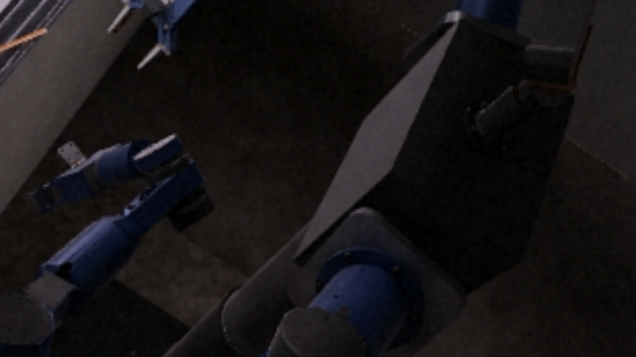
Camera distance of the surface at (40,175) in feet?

8.7

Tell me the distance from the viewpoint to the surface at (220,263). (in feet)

9.2

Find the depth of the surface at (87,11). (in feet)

6.4

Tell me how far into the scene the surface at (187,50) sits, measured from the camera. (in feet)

10.4

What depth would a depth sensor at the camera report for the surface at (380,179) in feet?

3.4

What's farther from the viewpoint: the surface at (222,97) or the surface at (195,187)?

surface at (222,97)

